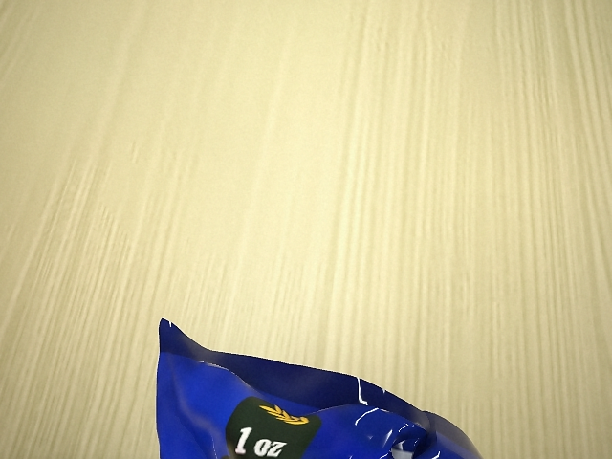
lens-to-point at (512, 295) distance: 30.3 cm.
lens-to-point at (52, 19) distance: 40.9 cm.
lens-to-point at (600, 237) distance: 31.5 cm.
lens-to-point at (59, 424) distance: 28.5 cm.
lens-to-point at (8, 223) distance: 33.7 cm.
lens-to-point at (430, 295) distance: 30.5 cm.
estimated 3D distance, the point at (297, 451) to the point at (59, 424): 19.2 cm.
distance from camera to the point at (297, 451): 13.5 cm.
